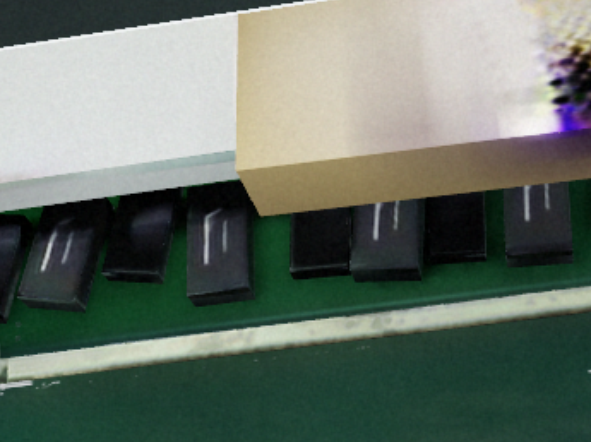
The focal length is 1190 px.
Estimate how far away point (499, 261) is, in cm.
165.1
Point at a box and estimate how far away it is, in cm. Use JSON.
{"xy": [131, 250], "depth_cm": 171.6}
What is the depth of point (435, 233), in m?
1.657
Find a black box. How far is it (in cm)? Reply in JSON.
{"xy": [60, 262], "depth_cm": 171.2}
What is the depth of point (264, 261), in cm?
170.9
